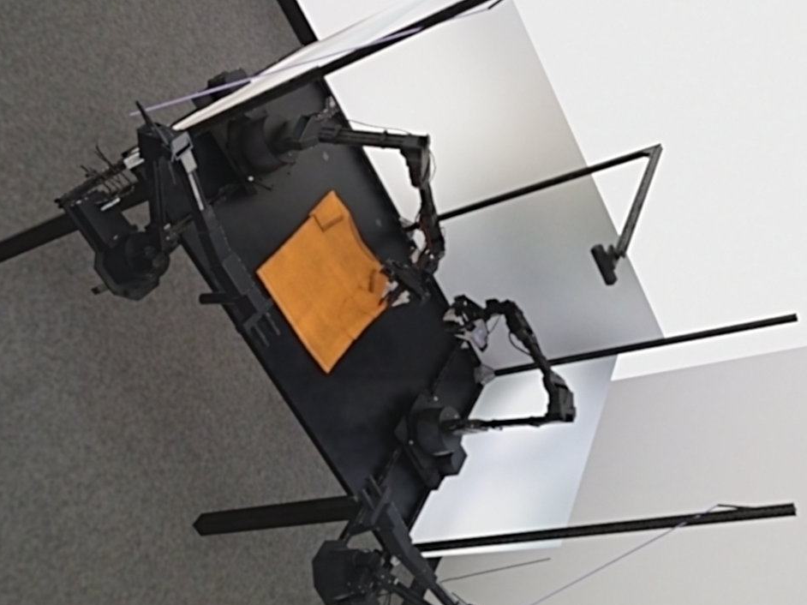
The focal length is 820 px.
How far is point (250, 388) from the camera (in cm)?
285.6
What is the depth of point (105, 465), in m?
2.330
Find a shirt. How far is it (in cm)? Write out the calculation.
Location: (325, 283)
Endpoints: (295, 232), (361, 331)
Span in pixels = sqrt((361 - 295)^2 + (331 - 232)^2) = 119 px
True span ≈ 31.7 cm
Distance from the camera = focal length * true span / span in pixels = 820 * 31.7 / 119 = 218.4 cm
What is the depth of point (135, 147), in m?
1.764
